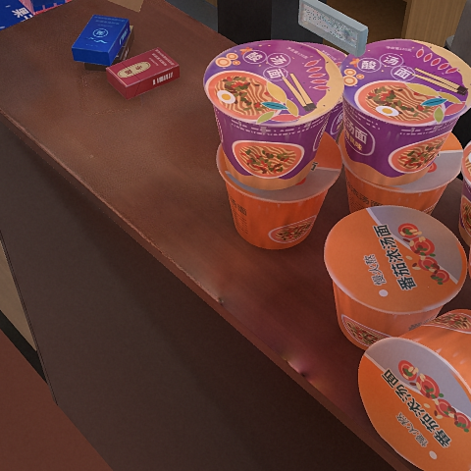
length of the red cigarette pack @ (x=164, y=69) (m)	0.094
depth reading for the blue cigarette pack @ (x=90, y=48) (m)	1.052
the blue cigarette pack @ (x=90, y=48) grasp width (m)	0.062
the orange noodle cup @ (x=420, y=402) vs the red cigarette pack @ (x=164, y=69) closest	orange noodle cup
